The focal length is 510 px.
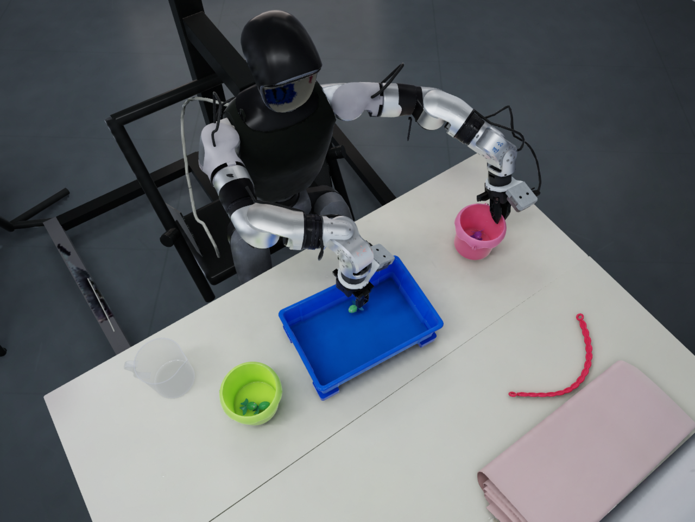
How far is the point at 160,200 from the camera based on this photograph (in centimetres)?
134.4

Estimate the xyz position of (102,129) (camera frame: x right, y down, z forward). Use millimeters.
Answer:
(-1168, -629, 2457)

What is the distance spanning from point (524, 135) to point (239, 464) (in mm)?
2082

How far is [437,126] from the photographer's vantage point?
1074 millimetres

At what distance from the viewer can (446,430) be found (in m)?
1.043

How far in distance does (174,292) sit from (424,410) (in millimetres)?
1297

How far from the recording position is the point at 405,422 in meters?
1.050

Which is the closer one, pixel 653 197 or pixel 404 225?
pixel 404 225

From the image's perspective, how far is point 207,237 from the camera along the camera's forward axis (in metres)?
1.566

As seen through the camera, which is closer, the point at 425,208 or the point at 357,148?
the point at 425,208

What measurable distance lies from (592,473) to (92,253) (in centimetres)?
194.5

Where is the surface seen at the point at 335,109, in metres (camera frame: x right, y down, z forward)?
(-0.024, -0.297, 1.010)

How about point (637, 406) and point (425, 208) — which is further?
point (425, 208)

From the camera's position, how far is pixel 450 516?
965mm

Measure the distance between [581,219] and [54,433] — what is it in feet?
7.263

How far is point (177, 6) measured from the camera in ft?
3.645

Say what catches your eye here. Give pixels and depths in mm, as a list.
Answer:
- green bucket (265, 385): 1082 mm
- pink bucket (472, 220): 1260 mm
- pink rectangular slab (586, 447): 986 mm
- red curved strap (583, 328): 1152 mm
- clear container (176, 380): 996 mm

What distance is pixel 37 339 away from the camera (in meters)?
1.925
